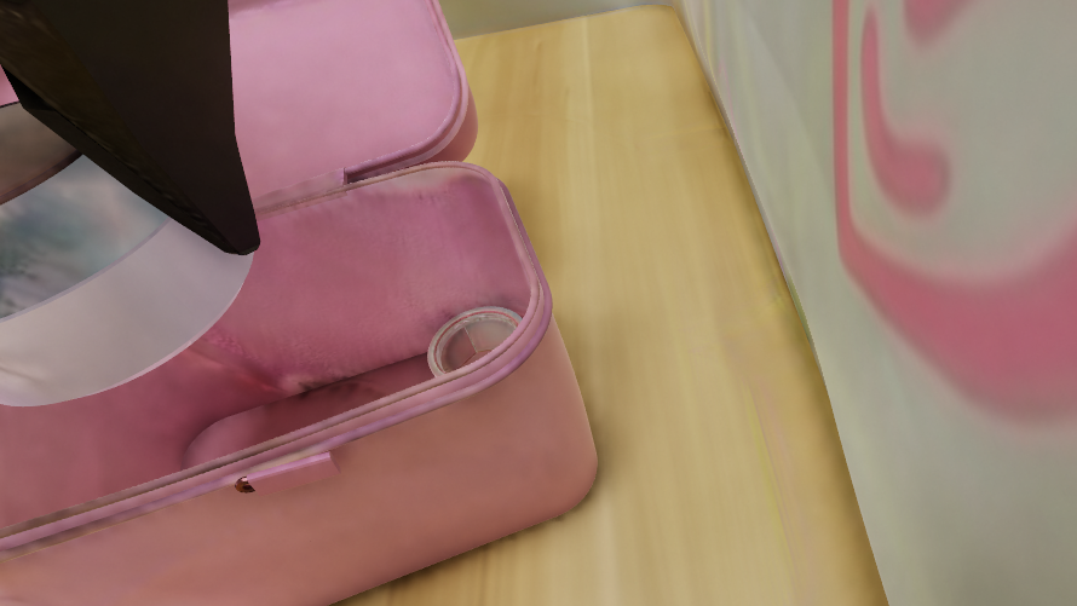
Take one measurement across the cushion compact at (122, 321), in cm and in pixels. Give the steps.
Actual size: about 2.7 cm
Endpoints: (94, 274), (151, 370)
Size in the image = sqrt((151 - 94)^2 + (370 - 274)^2) = 112 px
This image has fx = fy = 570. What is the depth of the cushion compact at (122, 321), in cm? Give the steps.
Distance = focal length * actual size / size in the image = 570 * 2.7 / 112 = 13.7 cm
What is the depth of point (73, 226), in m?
0.121
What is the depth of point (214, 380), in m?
0.266
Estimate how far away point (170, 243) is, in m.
0.137
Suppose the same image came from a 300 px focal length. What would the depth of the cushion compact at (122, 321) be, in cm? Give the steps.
Distance = focal length * actual size / size in the image = 300 * 2.7 / 112 = 7.2 cm
